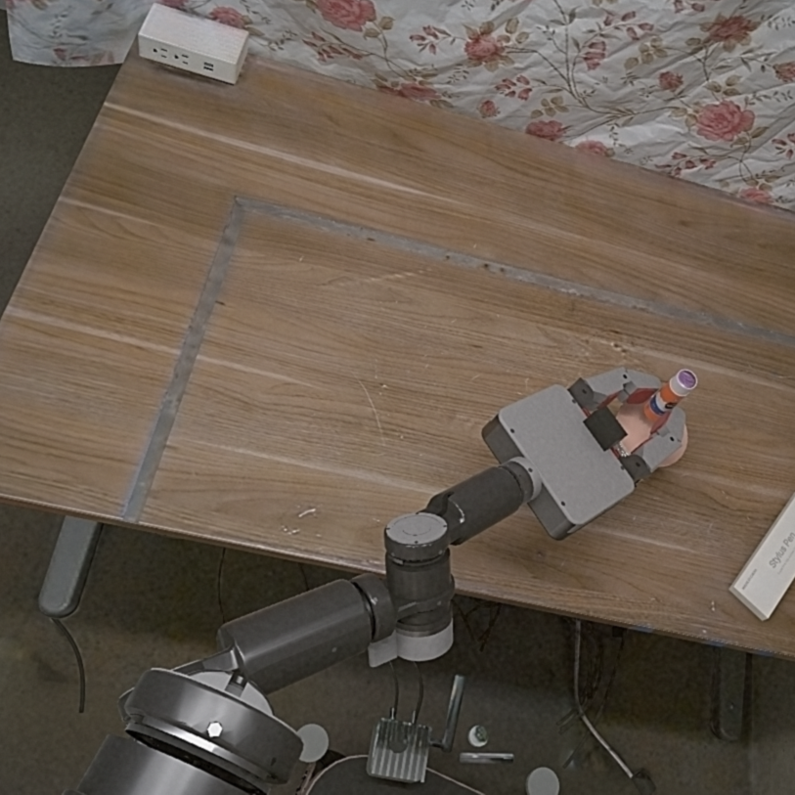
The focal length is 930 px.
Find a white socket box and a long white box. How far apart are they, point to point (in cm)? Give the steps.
White socket box: at (176, 47), depth ≈ 132.6 cm
Long white box: at (769, 568), depth ≈ 123.8 cm
Offset across the image ≈ 109.1 cm
Depth offset = 132.6 - 123.8 = 8.8 cm
Distance = √(offset across the image² + depth offset²) = √(109.1² + 8.8²) = 109.5 cm
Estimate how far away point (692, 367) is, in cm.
137.8
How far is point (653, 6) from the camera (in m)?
1.247
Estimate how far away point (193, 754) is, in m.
0.447
